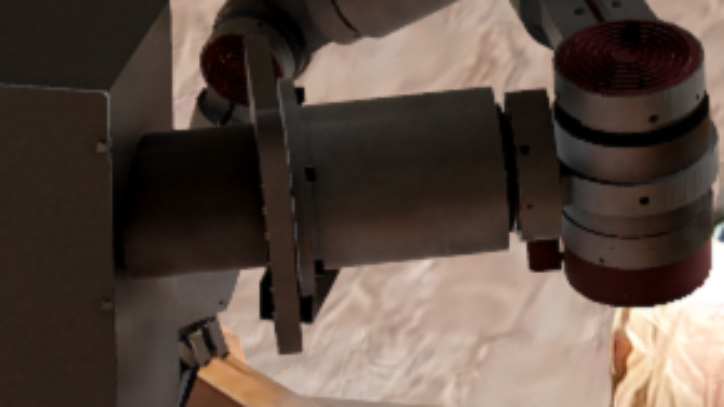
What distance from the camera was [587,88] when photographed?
3297 millimetres

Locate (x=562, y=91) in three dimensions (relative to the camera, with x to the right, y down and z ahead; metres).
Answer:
(0.123, -0.069, 3.313)

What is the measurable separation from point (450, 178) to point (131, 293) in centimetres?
21.1

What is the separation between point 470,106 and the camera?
10.917 feet

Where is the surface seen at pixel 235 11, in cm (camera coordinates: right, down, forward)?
(-8.6, -13.1, 371.6)

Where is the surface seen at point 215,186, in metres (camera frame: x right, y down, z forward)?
(-0.089, -0.011, 3.308)

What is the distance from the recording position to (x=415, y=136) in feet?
10.872

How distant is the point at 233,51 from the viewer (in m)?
3.697

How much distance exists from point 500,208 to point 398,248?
2.69 inches

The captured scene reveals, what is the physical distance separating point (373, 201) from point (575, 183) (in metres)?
0.127

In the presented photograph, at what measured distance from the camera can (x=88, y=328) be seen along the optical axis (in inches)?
130.21

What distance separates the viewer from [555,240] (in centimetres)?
338.6

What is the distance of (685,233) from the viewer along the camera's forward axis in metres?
3.350

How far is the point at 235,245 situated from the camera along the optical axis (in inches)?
130.67

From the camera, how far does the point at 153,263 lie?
10.902 feet
